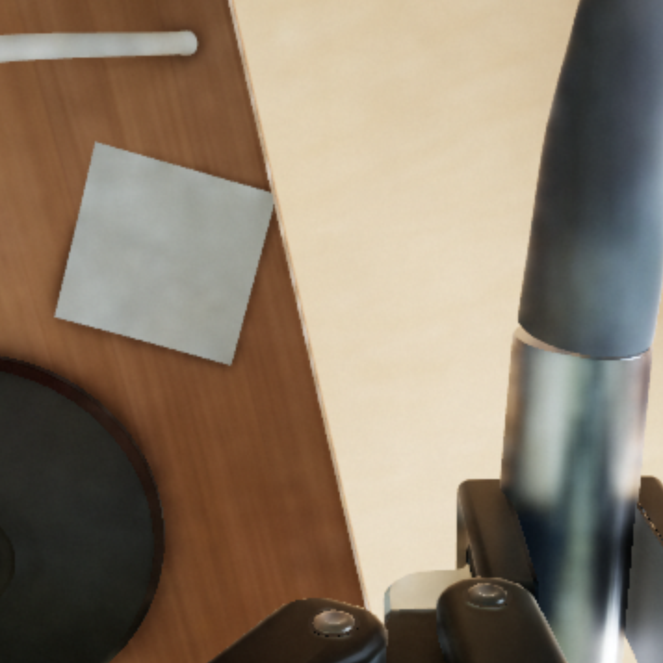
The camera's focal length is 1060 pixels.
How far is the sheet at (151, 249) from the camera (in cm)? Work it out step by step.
Real size ≈ 16.4 cm
Edges: (76, 229), (254, 278)
Size in the image = √((254 - 76)² + (278 - 229)²) = 185 px
Distance = focal length · real size / size in the image = 1060 · 16.4 / 185 = 94.0 cm
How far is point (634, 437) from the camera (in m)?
0.148
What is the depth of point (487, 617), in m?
0.119
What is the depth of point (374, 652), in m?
0.115
